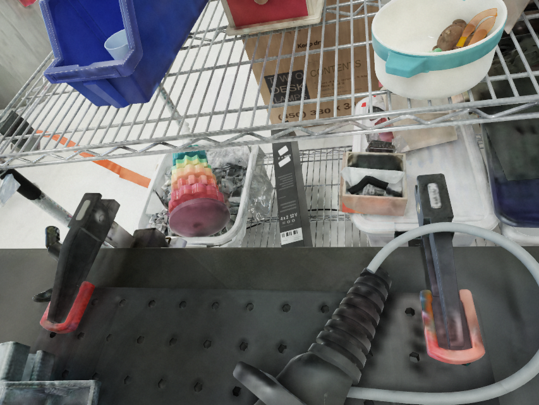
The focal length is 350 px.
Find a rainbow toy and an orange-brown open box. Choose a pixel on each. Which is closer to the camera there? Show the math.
Rainbow toy: pixel (185, 224), depth ~ 86.7 cm
Orange-brown open box: pixel (393, 202), depth ~ 73.9 cm
Compare the depths: 73.9 < 86.7
Closer: orange-brown open box
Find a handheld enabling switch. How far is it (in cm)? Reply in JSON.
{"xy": [352, 329], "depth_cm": 18.6}
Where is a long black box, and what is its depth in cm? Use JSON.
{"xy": [292, 185], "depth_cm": 98.4}
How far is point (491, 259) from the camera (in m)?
0.229
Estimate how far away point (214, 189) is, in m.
0.895
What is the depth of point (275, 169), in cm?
103.6
